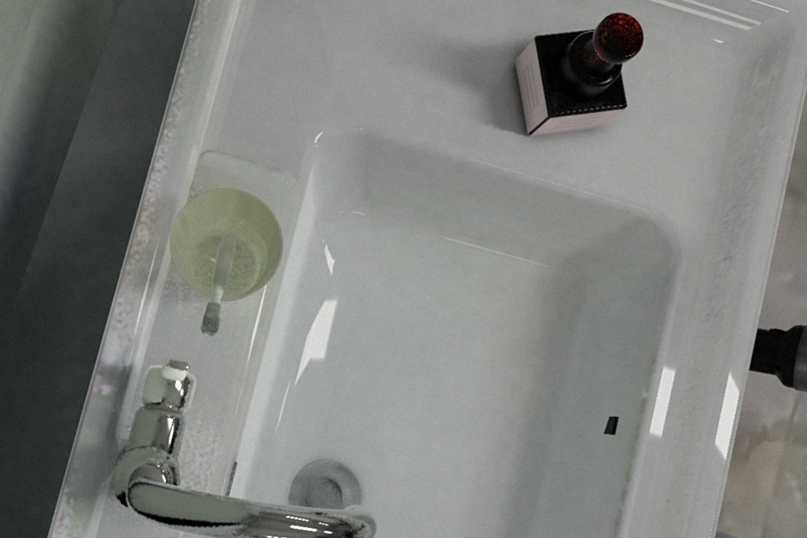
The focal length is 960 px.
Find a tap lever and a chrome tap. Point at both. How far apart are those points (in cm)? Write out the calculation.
Tap lever: at (179, 383), depth: about 65.5 cm
Chrome tap: at (151, 430), depth: about 65.0 cm
Difference across the image: about 3.6 cm
Depth difference = 65.5 - 65.0 = 0.5 cm
Distance = sqrt(difference across the image^2 + depth difference^2) = sqrt(3.6^2 + 0.5^2) = 3.6 cm
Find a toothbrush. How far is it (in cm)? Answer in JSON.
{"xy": [218, 290], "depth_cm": 63.4}
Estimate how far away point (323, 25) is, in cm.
78.5
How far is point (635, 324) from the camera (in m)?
0.844
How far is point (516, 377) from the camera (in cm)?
92.4
